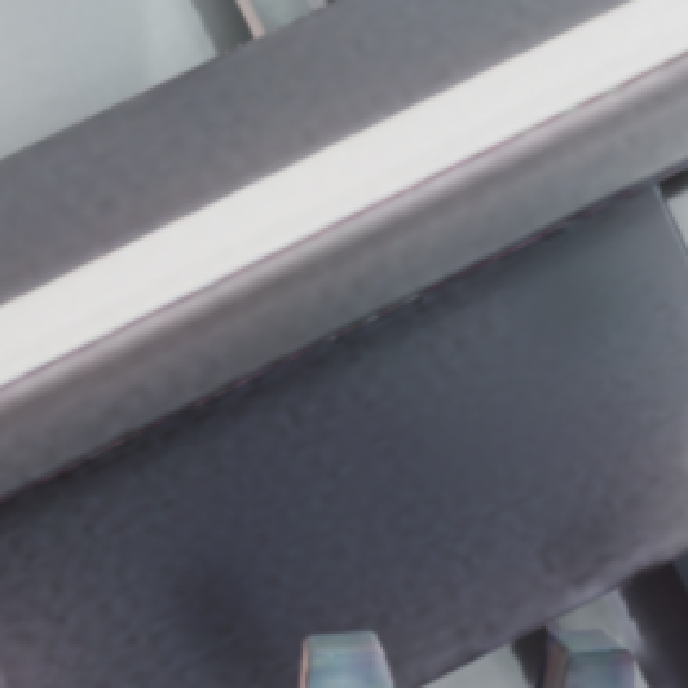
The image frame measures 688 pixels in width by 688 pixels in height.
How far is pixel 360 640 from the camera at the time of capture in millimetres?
124

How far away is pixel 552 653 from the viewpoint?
126 mm

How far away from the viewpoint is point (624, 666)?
12.1 cm

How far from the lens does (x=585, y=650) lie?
0.399ft
